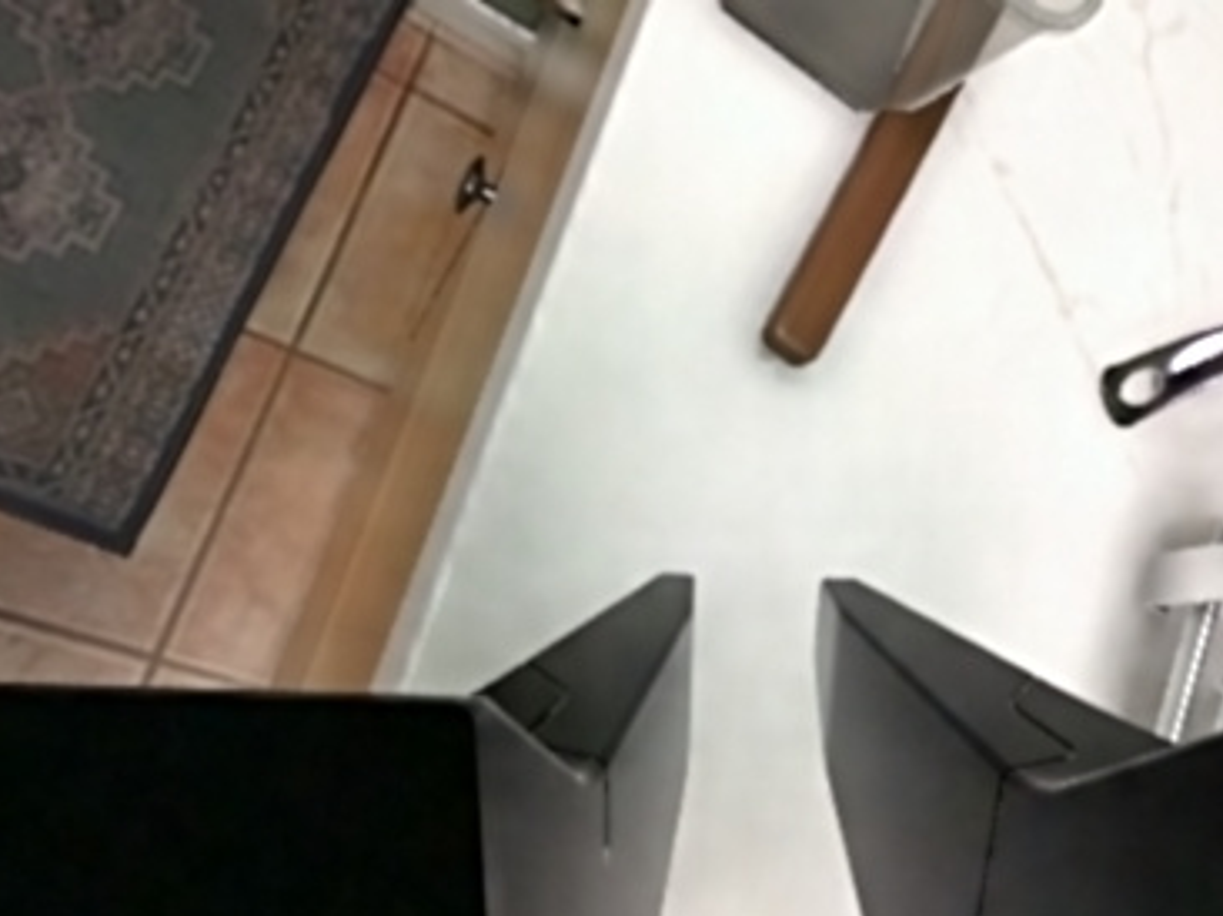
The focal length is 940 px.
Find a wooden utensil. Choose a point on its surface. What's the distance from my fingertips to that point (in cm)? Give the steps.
Where the fingertips would meet: at (755, 621), depth ~ 10.8 cm
Wooden utensil: at (857, 192), depth ~ 21.7 cm
Ahead = object depth - fingertip depth = 21.7 - 10.8 = 10.9 cm
Right of the fingertips ~ 2.8 cm
Down from the fingertips ~ -8.9 cm
Straight-line distance = sqrt(ahead**2 + right**2 + down**2) = sqrt(10.9**2 + 2.8**2 + (-8.9)**2) = 14.3 cm
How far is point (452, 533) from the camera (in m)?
0.182
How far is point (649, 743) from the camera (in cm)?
7.1
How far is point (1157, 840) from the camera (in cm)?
4.1
